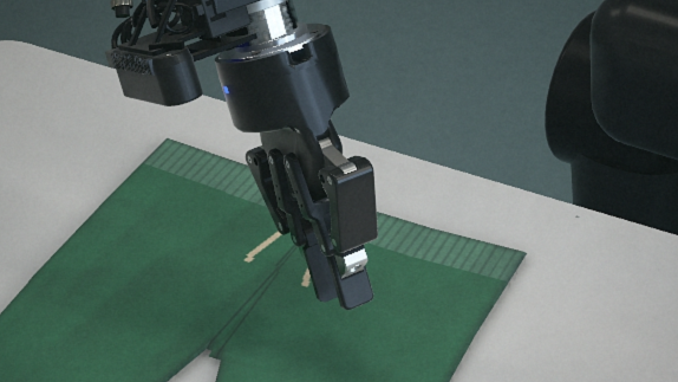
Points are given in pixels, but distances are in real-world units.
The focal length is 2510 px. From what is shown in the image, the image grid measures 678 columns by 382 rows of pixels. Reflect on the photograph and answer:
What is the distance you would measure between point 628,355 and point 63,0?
1.785 m

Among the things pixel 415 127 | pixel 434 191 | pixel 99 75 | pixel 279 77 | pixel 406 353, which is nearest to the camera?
pixel 279 77

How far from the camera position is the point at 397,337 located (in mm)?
1645

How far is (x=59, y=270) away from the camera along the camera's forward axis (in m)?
1.726

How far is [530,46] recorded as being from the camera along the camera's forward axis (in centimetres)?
311.3

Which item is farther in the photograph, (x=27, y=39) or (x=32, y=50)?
(x=27, y=39)

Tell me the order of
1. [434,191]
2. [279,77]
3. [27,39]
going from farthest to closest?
[27,39]
[434,191]
[279,77]

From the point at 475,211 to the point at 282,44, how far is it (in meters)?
0.268

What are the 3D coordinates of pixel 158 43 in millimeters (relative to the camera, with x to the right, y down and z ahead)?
(-107, -88, 1497)

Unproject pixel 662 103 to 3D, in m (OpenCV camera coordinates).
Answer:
(0.233, -0.063, 1.806)

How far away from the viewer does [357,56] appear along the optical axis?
3.131 m

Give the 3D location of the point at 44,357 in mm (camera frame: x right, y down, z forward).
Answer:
(-195, 110, 1661)

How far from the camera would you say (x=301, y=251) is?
1610 mm

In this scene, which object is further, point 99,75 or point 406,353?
point 99,75

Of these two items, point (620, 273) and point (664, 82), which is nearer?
point (620, 273)

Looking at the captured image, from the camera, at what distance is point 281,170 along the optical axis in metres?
1.574

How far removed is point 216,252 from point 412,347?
17.0 centimetres

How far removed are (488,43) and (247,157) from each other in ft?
5.029

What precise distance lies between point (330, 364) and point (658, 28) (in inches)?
14.16

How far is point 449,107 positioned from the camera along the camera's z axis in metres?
3.037

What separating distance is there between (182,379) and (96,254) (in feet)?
0.457

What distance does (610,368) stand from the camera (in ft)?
5.288

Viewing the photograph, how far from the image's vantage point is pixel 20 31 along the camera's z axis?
323.7cm
